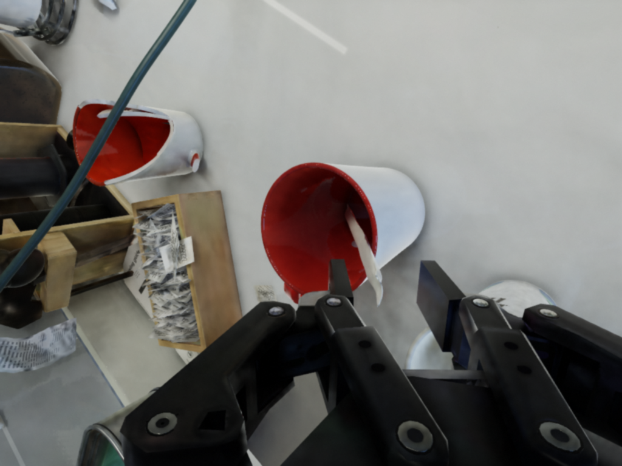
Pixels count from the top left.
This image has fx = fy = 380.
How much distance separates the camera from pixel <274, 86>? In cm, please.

37.8 centimetres.

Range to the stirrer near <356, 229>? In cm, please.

25.9 centimetres.

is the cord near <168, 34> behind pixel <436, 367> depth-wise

Yes.

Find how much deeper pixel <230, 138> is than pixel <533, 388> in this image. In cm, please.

34.6 centimetres.

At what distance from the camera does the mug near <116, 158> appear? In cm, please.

43.6 centimetres.

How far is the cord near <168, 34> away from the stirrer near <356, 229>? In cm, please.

24.2 centimetres.

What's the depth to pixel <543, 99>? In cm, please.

25.4 centimetres.

